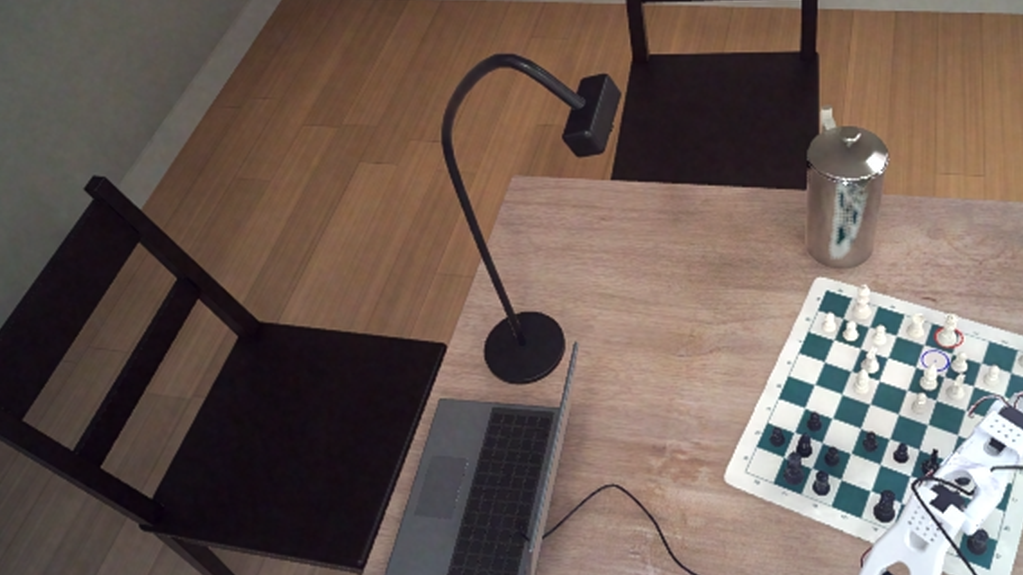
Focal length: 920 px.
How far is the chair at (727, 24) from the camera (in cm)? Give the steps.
True size ≈ 41.4 cm
Edges: (629, 24), (817, 25)
Size in the image = √((817 − 629)² + (25 − 24)²) = 188 px
Distance = focal length × true size ÷ size in the image = 920 × 41.4 ÷ 188 = 202.6 cm
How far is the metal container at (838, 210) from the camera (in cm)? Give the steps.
True size ≈ 9.9 cm
Edges: (807, 207), (878, 215)
Size in the image = √((878 − 807)² + (215 − 207)²) = 71 px
Distance = focal length × true size ÷ size in the image = 920 × 9.9 ÷ 71 = 128.3 cm
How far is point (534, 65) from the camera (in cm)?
72.7
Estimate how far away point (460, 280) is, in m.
2.387
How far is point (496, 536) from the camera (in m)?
1.154
